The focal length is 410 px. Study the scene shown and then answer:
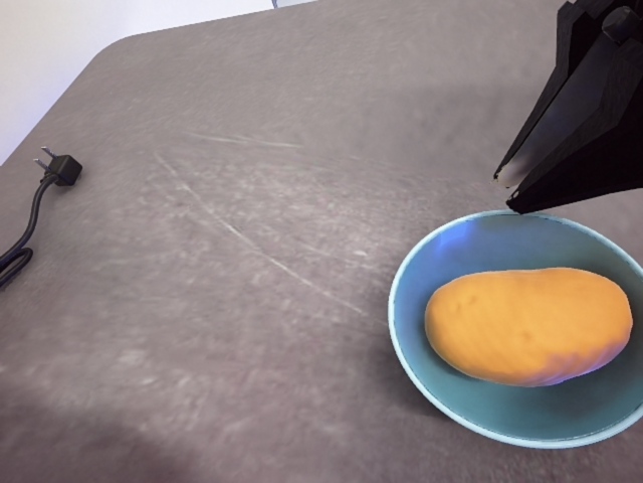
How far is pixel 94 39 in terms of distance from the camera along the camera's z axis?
671 mm

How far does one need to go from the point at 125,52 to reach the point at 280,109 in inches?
14.24

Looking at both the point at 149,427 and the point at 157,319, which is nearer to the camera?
the point at 149,427

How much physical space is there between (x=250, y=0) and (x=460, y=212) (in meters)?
1.120

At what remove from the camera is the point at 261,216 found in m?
0.354

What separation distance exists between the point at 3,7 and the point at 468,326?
689mm

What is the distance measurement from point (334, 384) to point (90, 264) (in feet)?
0.853

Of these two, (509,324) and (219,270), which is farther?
(219,270)

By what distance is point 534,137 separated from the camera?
0.199 m

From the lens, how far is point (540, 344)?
174 millimetres

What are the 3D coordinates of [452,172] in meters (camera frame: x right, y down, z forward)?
(0.104, -0.055, 0.327)

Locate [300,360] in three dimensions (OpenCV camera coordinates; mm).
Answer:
(-13, 78, 268)

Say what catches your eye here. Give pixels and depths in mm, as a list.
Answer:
- orange brown potato (482, 318): 188 mm
- black power cord (61, 174): 439 mm

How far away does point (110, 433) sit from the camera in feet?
0.899

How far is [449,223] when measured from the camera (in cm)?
22.7

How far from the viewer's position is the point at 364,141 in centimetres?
37.6

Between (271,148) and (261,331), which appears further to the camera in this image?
(271,148)

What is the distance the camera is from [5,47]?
541 millimetres
